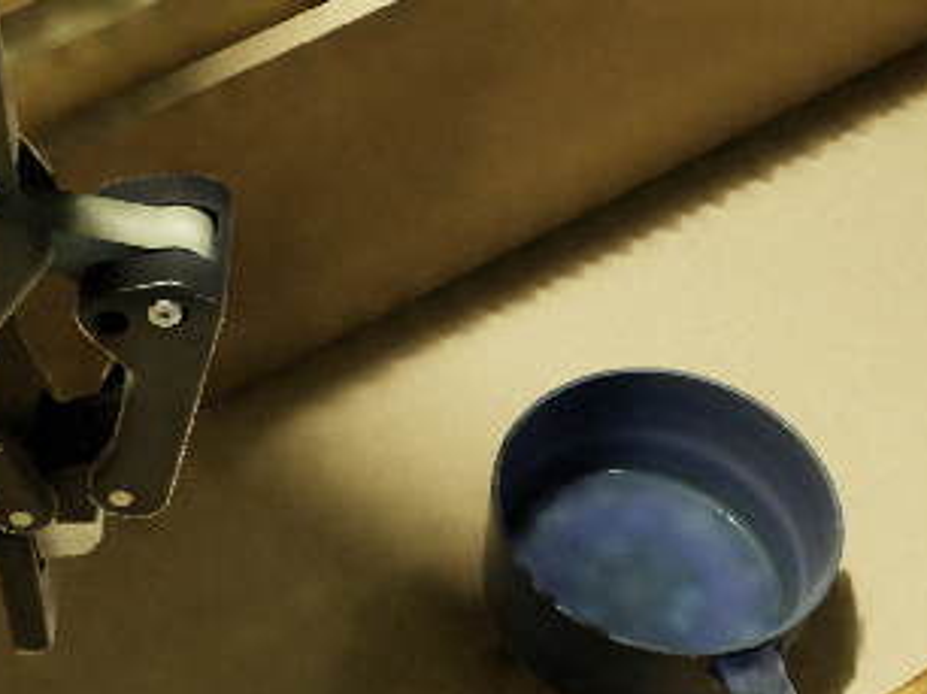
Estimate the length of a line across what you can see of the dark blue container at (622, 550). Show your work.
True span ≈ 10.7 cm
Opposite edges: (494, 473), (808, 615)
Span in pixels = √((808 − 494)² + (615 − 473)²) = 345 px
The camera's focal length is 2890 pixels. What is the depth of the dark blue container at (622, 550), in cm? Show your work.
Distance from the camera = focal length × true span ÷ span in pixels = 2890 × 10.7 ÷ 345 = 89.6 cm
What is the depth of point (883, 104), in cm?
104.2
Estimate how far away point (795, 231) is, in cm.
100.7
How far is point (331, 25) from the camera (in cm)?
82.8
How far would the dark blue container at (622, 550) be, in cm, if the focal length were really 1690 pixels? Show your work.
Distance from the camera = focal length × true span ÷ span in pixels = 1690 × 10.7 ÷ 345 = 52.4 cm
